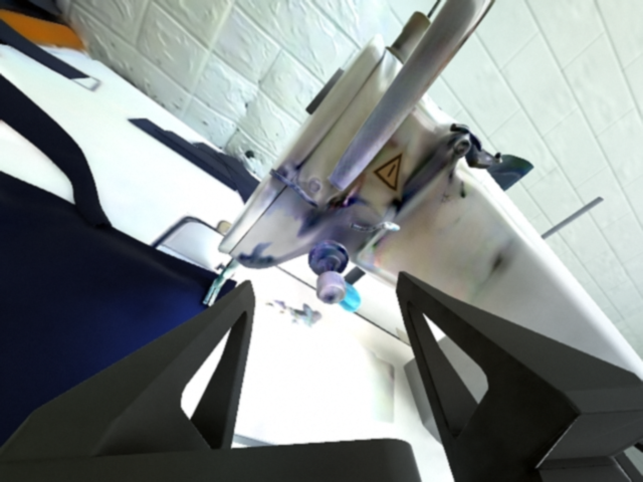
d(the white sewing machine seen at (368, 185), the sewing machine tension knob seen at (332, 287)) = 53 mm
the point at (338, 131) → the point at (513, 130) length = 538 mm
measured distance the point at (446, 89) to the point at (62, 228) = 549 mm
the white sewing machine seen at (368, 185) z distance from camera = 116 mm
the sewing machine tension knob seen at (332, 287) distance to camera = 110 mm
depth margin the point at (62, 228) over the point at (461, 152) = 53 mm
